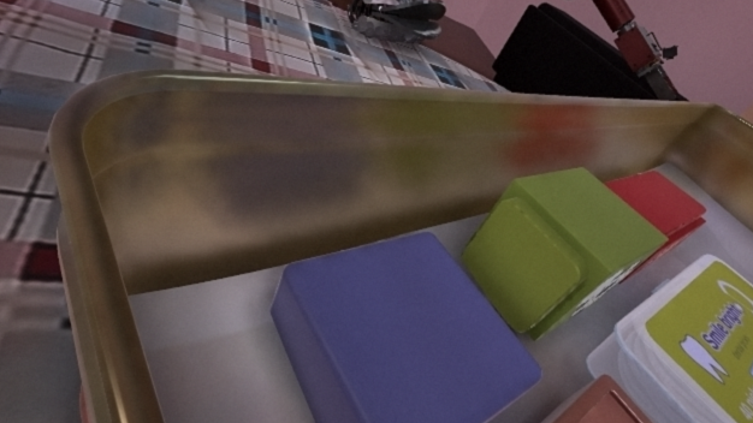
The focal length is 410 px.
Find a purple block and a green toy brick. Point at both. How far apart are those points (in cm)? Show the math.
Purple block: at (437, 367), depth ≈ 7.0 cm
Green toy brick: at (570, 224), depth ≈ 9.9 cm
Difference in the image plane ≈ 4.3 cm
Depth difference = 9.9 − 7.0 = 2.9 cm
Distance = √(difference in the image plane² + depth difference²) = √(4.3² + 2.9²) = 5.2 cm
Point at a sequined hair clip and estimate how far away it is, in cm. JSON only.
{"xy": [413, 16], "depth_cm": 27.1}
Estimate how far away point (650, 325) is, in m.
0.10
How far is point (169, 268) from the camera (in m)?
0.08
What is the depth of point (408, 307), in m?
0.08
